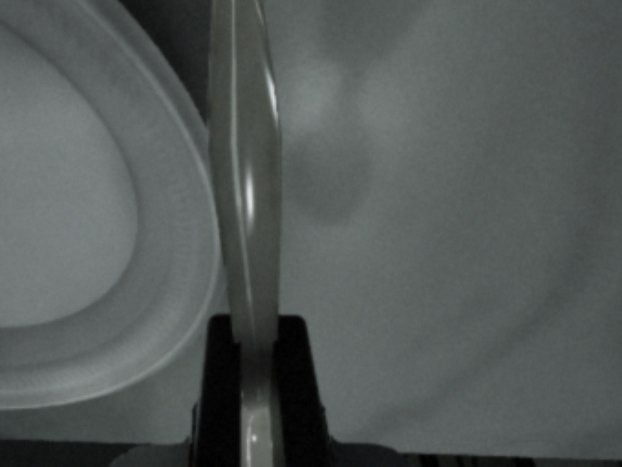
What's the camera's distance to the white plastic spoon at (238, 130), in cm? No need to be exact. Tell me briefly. The distance between the lens and the white plastic spoon at (238, 130) is 5 cm.
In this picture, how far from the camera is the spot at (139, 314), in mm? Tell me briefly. From the lens, the spot at (139, 314) is about 182 mm away.
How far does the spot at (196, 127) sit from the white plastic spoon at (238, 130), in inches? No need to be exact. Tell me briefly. Straight-line distance, the white plastic spoon at (238, 130) to the spot at (196, 127): 3 in.
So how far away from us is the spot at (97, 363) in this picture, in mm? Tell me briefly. The distance between the lens and the spot at (97, 363) is 191 mm.
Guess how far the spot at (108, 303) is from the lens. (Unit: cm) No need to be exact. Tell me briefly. Looking through the camera, the spot at (108, 303) is about 19 cm away.
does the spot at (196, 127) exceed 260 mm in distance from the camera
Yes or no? no
